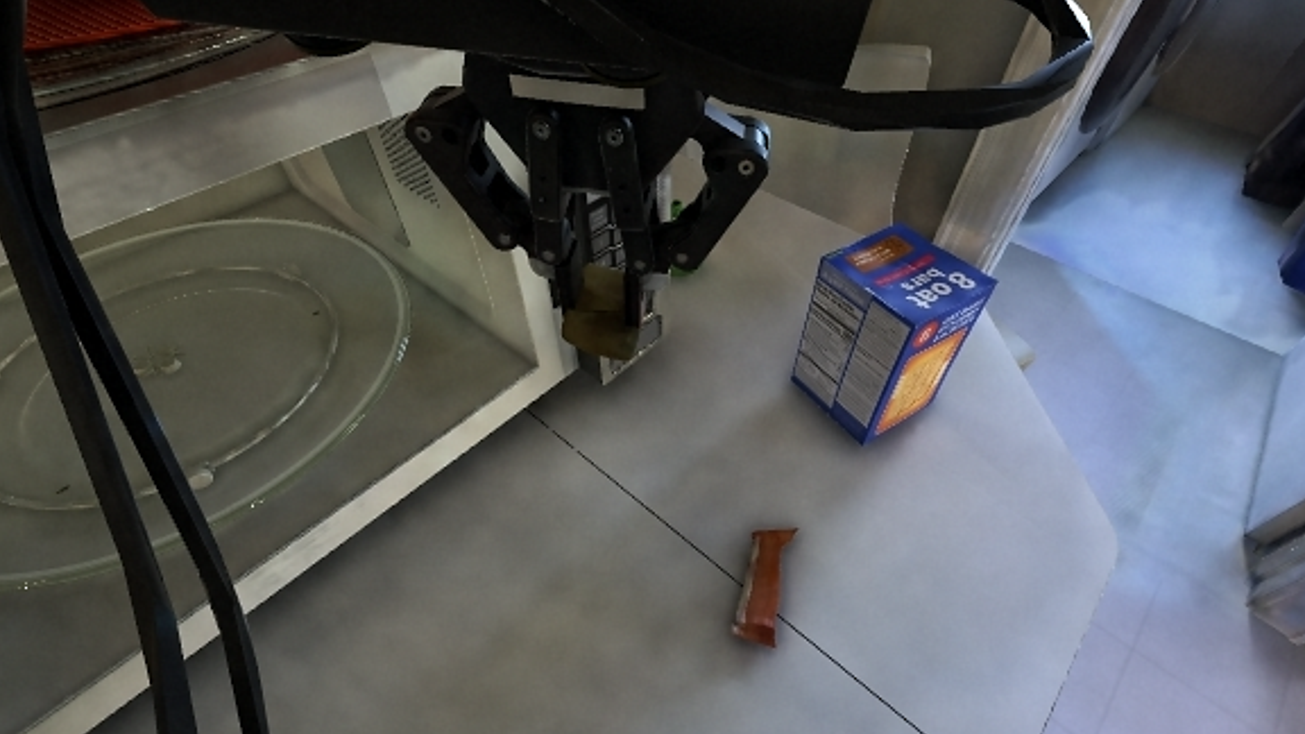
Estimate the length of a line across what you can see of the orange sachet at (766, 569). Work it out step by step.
True size ≈ 8.2 cm
Edge pixels: (753, 641), (774, 530)
Size in pixels = √((774 - 753)² + (641 - 530)²) = 113 px
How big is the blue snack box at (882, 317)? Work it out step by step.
True size ≈ 16.2 cm
Edge pixels: (829, 416), (926, 238)
Size in pixels = √((926 - 829)² + (416 - 238)²) = 203 px
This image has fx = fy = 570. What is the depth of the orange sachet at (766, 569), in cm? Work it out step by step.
Depth = focal length · true size / size in pixels = 570 · 8.2 / 113 = 41.4 cm
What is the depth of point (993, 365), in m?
0.555
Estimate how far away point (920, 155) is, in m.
1.079
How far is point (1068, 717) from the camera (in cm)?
101.8
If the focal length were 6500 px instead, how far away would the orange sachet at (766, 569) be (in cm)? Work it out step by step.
Depth = focal length · true size / size in pixels = 6500 · 8.2 / 113 = 471.7 cm
